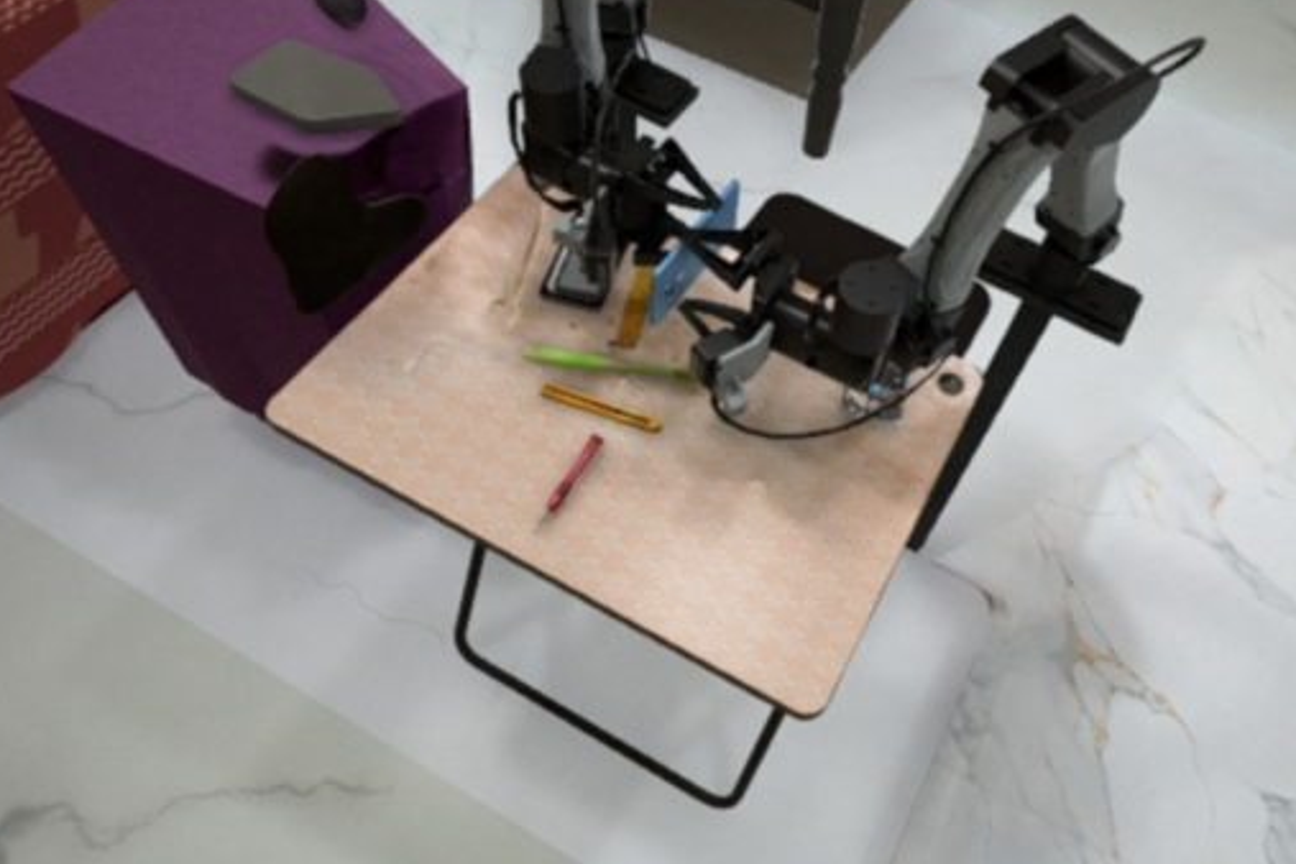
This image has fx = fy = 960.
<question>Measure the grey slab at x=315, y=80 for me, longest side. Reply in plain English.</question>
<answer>Around 0.191 meters, longest side.</answer>
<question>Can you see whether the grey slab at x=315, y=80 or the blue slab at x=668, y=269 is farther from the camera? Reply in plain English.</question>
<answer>The grey slab sits farther back.</answer>
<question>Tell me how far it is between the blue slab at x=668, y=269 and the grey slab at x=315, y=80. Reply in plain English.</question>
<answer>My estimate is 0.590 meters.</answer>
